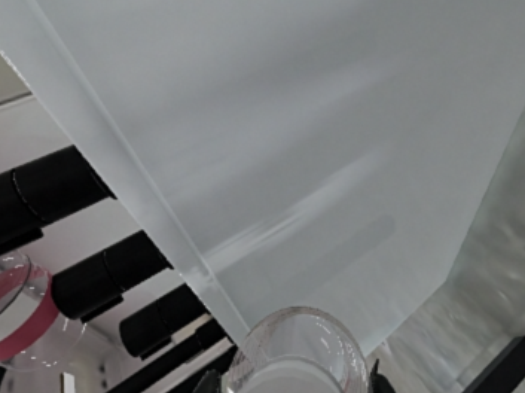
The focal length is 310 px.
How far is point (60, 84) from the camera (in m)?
0.145
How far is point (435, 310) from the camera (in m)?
1.116
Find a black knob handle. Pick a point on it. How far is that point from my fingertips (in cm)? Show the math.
Where the fingertips would meet: pixel (295, 386), depth ≈ 8.6 cm
Black knob handle: pixel (143, 337), depth ≈ 31.3 cm
Ahead = object depth - fingertip depth = 31.3 - 8.6 = 22.7 cm
Right of the fingertips ≈ -15.6 cm
Down from the fingertips ≈ 11.4 cm
Total distance = √(ahead² + right² + down²) = √(22.7² + (-15.6)² + 11.4²) = 29.8 cm
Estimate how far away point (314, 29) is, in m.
0.214
